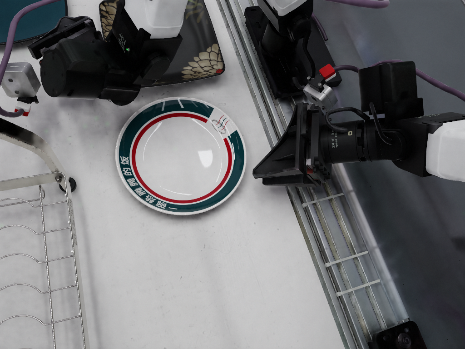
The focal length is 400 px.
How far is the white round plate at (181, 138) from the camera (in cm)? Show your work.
Physical size ~ 20.5 cm
Edges: (115, 156), (246, 156)
Size in pixels = 246 - 115 = 131 px
Depth = focal length * physical size / size in pixels = 400 * 20.5 / 131 = 62.6 cm
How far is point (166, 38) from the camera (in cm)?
49.0
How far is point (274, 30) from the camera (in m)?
0.67
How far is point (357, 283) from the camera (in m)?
0.62
